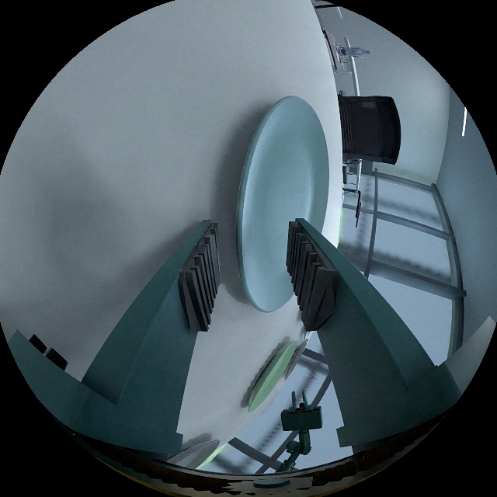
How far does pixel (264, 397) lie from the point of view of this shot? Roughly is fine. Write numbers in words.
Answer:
Thirty-one centimetres.
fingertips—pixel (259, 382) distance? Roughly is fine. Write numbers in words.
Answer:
Twenty-six centimetres.
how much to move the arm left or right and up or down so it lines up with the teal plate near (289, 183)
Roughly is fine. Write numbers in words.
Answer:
Right by three centimetres, then up by two centimetres.
